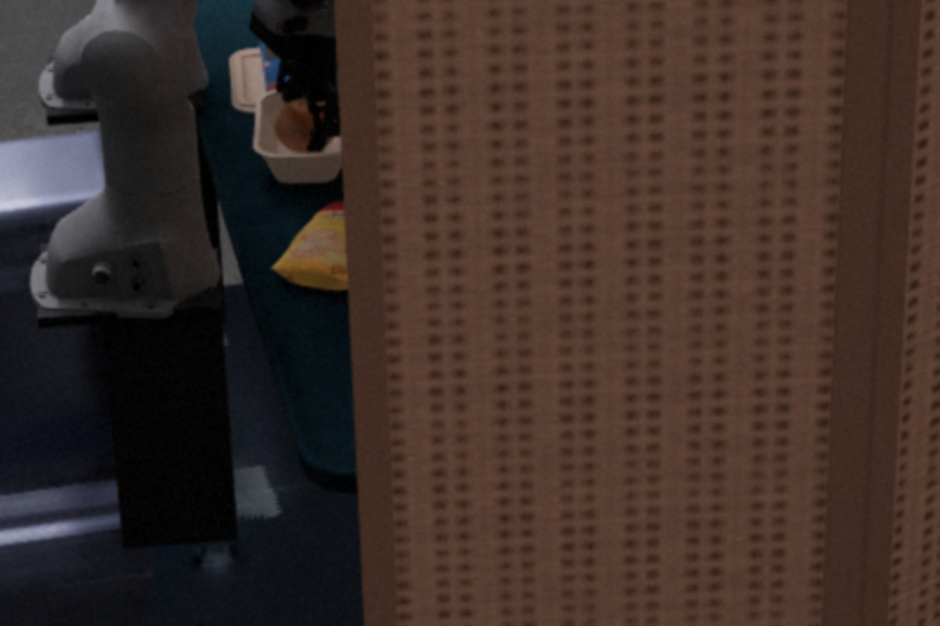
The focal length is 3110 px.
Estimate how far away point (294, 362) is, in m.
3.519
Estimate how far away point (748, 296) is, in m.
2.925
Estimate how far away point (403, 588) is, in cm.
308.3
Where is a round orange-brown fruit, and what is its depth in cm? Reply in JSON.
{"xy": [292, 133], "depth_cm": 387.7}
